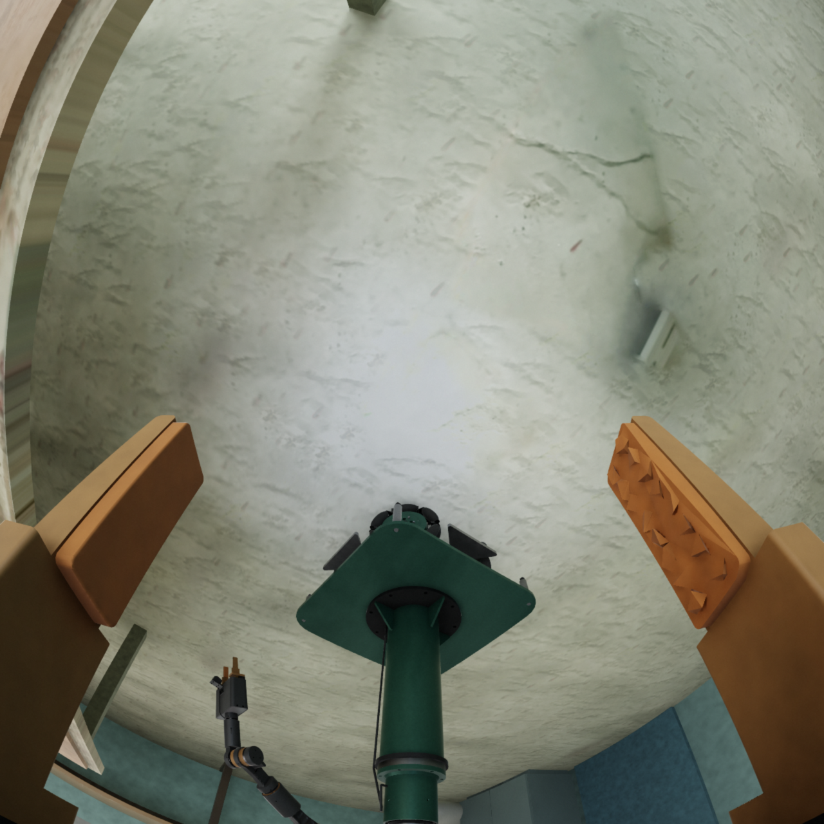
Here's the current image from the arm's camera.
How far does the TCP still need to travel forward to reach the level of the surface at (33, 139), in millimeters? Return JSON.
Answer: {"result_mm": 196}
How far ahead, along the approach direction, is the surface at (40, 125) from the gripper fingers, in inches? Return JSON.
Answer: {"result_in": 7.7}
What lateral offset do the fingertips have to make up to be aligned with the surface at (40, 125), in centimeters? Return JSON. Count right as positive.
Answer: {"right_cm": -27.8}
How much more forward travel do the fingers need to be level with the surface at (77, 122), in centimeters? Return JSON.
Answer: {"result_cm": 22.0}
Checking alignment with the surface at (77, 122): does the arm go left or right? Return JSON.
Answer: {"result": "left"}
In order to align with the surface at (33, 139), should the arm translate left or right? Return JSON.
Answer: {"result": "left"}
